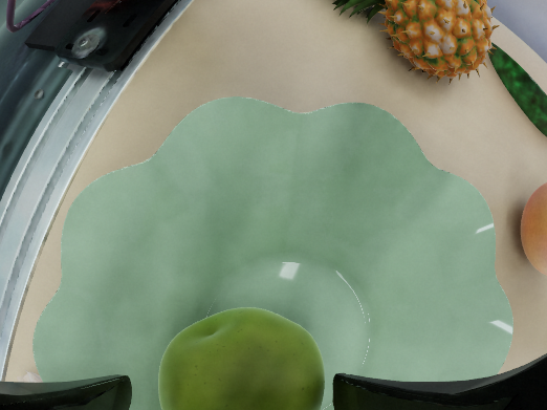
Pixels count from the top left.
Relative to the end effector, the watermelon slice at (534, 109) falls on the right.
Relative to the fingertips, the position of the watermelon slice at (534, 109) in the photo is higher.
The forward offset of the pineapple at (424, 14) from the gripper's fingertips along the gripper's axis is 0.09 m.
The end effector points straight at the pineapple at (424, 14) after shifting 0.13 m to the right and 0.17 m up.
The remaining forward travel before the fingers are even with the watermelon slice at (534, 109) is 0.11 m.
